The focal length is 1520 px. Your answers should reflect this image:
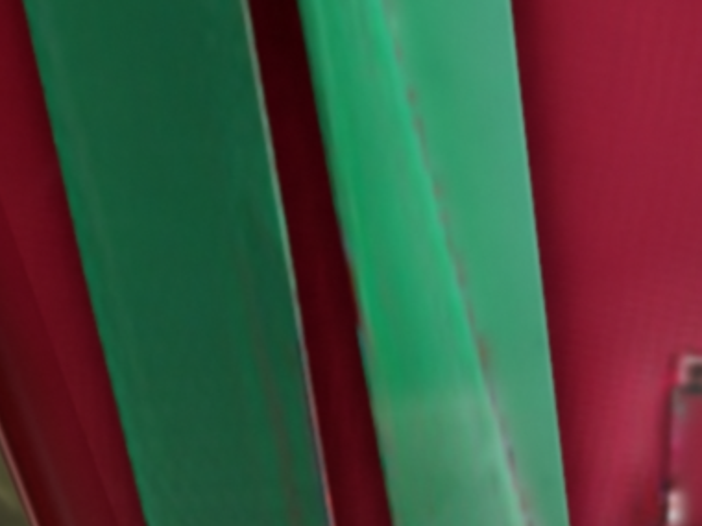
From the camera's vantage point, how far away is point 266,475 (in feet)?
0.444

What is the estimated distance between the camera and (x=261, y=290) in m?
0.126

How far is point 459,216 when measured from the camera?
0.121 m

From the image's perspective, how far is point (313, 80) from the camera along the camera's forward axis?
0.116m

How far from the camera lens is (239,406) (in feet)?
0.432

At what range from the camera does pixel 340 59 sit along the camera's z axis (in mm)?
115

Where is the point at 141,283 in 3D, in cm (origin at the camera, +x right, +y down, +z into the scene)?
(-1.7, 0.2, 12.6)

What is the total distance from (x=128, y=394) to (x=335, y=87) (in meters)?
0.034

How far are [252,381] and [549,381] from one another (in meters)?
0.025

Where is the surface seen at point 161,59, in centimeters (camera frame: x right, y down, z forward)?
(-1.4, -1.6, 11.6)

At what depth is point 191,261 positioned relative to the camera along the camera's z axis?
0.409 feet

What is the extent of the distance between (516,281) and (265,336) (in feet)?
0.071

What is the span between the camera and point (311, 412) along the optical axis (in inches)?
5.19

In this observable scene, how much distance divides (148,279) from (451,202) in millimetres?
26
